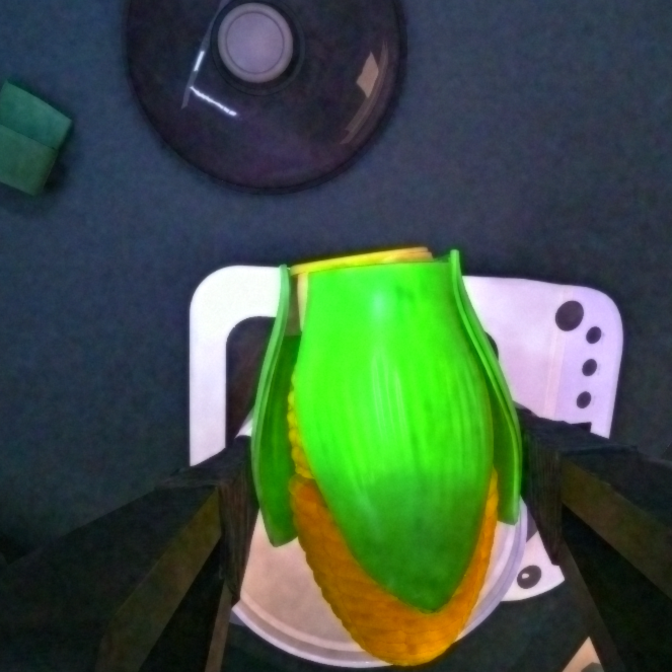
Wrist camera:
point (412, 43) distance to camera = 29.7 cm
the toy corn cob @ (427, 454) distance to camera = 11.7 cm
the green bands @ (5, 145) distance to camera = 28.1 cm
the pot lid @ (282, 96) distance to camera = 29.0 cm
